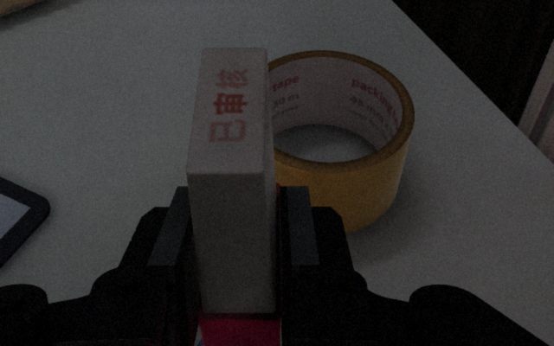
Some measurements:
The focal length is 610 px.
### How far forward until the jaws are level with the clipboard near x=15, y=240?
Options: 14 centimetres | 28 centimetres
14 centimetres

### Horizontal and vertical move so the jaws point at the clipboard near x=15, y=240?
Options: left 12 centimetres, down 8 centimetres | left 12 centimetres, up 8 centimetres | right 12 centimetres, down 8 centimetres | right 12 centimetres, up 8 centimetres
left 12 centimetres, down 8 centimetres

